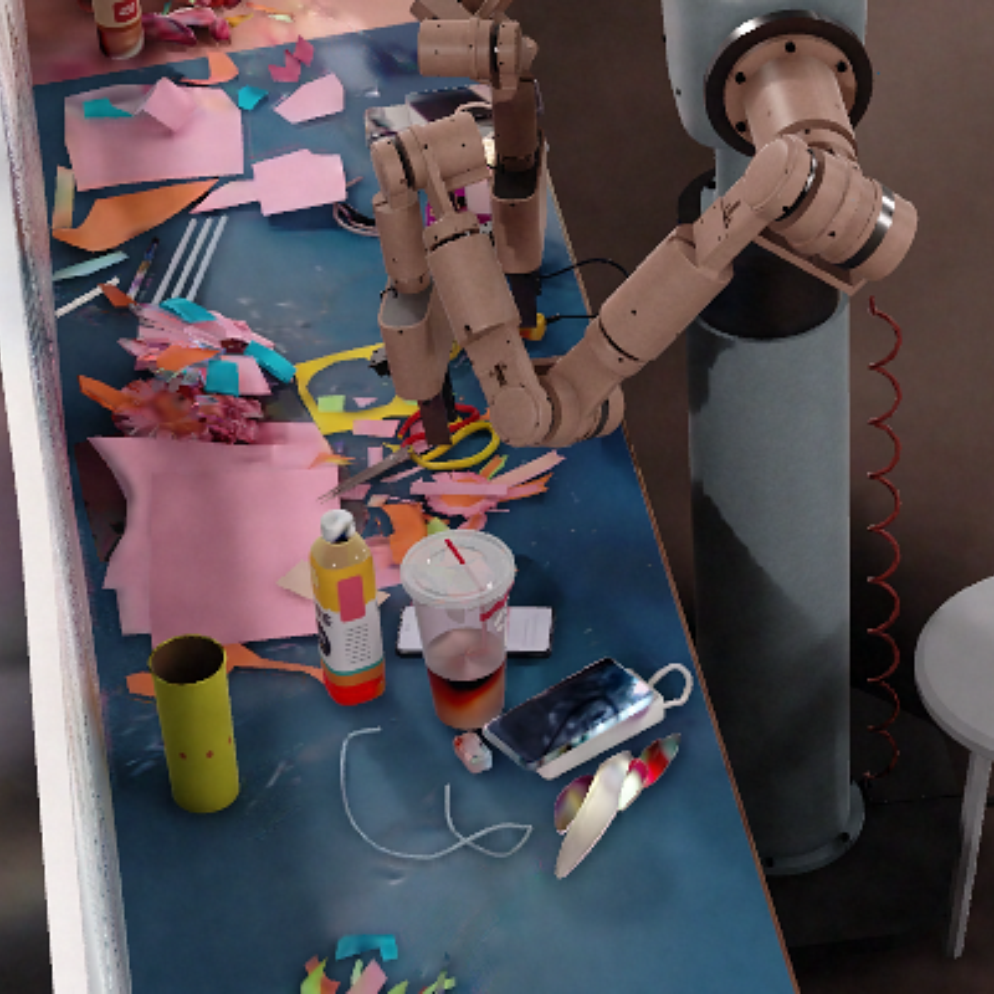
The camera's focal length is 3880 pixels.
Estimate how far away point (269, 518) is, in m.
4.093
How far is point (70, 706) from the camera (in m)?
3.216
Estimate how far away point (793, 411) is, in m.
4.185
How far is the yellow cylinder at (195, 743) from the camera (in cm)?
388.0
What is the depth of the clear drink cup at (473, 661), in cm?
377.9
